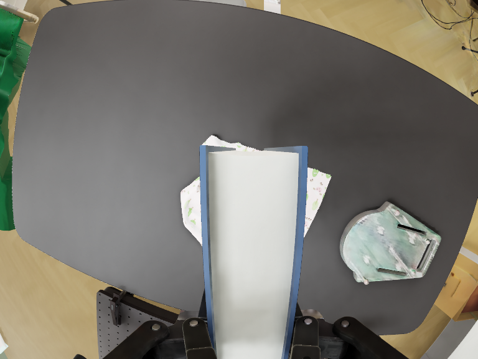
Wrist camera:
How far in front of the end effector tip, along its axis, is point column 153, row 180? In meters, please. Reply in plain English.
The forward offset of point column 153, row 180 from the gripper's fingertips along the approach axis is 0.326m.

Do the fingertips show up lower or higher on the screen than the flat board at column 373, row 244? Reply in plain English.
The fingertips are lower in the image.

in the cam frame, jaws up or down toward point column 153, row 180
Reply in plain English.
For pointing at point column 153, row 180, the required shift in the wrist image is up.

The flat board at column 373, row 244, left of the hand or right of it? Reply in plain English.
Relative to the end effector, the flat board at column 373, row 244 falls on the right.

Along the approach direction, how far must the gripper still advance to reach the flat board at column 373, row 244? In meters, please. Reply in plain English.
The remaining forward travel before the fingers are even with the flat board at column 373, row 244 is 0.289m.

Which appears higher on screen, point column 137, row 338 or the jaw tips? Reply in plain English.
The jaw tips are higher in the photo.

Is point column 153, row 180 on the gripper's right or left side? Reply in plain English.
To line up with point column 153, row 180, the gripper must shift left.

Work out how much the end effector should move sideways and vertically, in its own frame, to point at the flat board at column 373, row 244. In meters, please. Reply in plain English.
The sideways and vertical offset from the gripper's axis to the flat board at column 373, row 244 is 0.278m to the right and 0.089m down.

